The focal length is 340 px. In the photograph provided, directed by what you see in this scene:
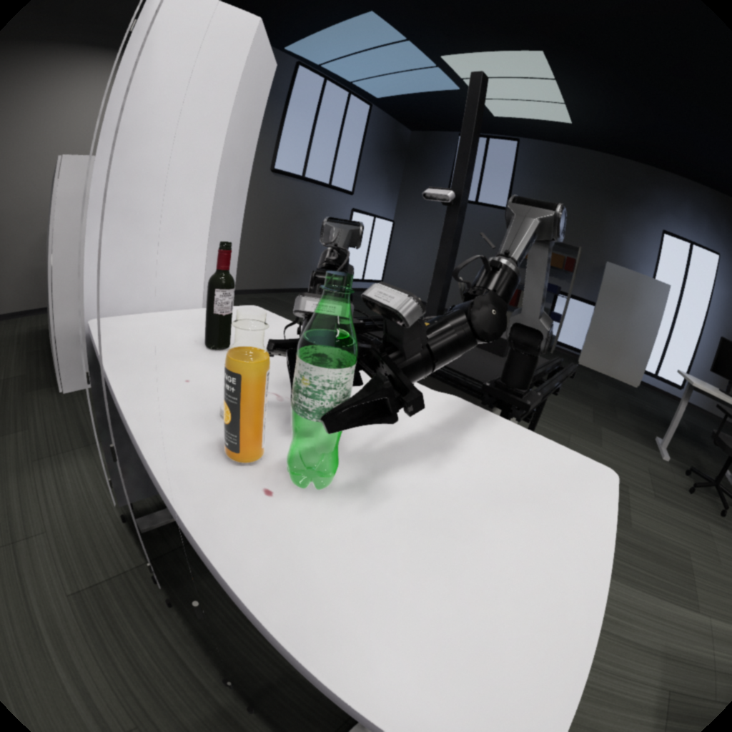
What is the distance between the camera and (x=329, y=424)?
0.331 m

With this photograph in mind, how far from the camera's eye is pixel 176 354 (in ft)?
2.143

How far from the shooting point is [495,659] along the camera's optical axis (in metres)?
0.198

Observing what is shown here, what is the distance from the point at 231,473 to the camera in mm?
372

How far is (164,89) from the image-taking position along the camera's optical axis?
62.2 cm

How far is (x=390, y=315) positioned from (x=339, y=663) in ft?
1.027

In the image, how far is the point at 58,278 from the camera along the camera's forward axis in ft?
4.286

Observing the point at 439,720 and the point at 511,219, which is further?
the point at 511,219

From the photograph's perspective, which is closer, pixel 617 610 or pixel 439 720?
pixel 439 720

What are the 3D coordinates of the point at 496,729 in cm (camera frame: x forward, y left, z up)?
(13.5, -9.6, -26.8)

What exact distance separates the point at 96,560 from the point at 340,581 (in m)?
1.100

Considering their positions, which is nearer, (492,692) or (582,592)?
(492,692)

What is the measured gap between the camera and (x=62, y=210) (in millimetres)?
1183

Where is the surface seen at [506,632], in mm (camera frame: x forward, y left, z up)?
(225, -127, -241)

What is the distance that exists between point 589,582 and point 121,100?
135.3 centimetres

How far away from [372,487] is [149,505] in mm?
1145

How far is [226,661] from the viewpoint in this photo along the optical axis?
625mm
